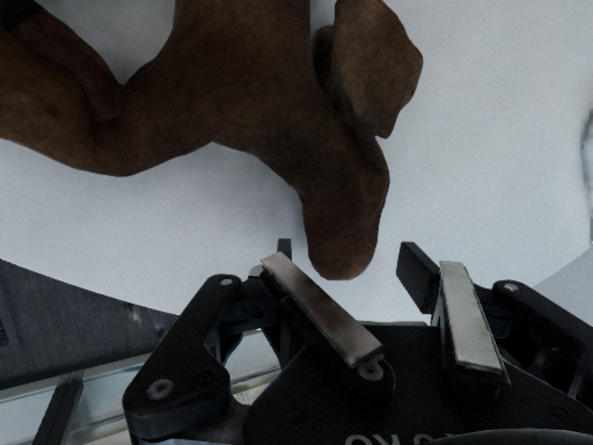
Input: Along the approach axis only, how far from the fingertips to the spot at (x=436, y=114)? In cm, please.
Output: 5.3 centimetres forward.
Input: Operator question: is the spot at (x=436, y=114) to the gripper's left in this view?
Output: No.
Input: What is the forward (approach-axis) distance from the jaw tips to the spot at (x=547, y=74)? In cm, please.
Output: That'd be 9.7 centimetres.
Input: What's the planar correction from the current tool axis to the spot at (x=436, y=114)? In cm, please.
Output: The gripper should go 6.9 centimetres right and 7.6 centimetres up.
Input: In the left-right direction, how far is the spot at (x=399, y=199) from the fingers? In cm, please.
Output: About 4.6 centimetres right.
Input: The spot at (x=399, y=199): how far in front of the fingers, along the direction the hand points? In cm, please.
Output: It's 4.1 centimetres.
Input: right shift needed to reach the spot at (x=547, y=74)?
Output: Yes.
